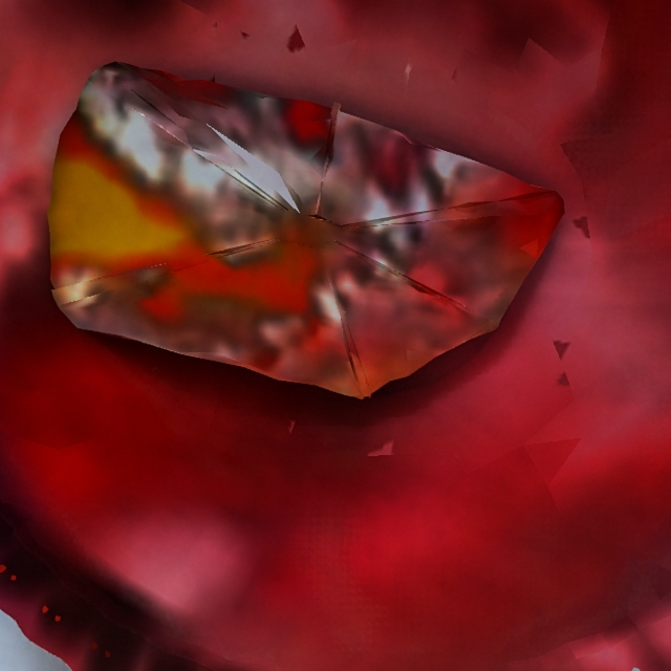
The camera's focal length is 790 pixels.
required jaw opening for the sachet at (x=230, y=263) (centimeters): 5.2
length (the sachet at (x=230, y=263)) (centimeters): 8.5
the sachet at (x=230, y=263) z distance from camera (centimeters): 14.0
